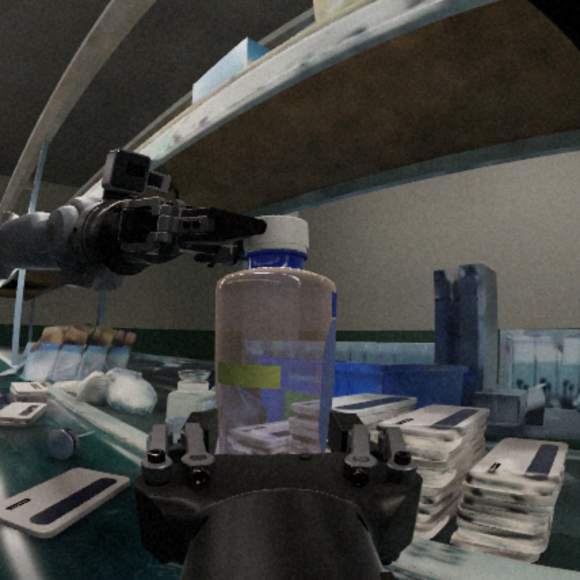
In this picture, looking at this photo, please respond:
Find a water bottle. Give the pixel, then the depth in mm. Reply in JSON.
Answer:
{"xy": [255, 305], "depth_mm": 188}

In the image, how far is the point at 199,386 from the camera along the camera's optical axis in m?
0.471

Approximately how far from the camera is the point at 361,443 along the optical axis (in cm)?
13.1

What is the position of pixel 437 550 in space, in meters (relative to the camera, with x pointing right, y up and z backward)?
(0.120, -0.195, -0.245)

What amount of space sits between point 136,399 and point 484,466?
2.334ft

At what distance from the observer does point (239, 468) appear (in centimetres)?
12.3

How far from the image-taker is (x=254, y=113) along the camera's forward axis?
591 millimetres

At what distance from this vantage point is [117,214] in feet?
1.053

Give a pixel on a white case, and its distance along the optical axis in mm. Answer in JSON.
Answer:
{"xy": [449, 419], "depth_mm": 365}

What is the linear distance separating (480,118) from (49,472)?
2.649 ft

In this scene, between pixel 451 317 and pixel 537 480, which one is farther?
pixel 451 317

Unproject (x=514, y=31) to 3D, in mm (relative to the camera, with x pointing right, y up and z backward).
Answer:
(277, 308, -357)

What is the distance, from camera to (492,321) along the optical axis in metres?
0.957

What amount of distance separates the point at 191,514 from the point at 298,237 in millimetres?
151

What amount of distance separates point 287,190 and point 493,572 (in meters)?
0.873

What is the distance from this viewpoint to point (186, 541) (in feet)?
0.291

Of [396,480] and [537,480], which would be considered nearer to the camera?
[396,480]

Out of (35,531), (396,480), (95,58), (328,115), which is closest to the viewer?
(396,480)

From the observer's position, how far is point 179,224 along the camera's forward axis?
0.781ft
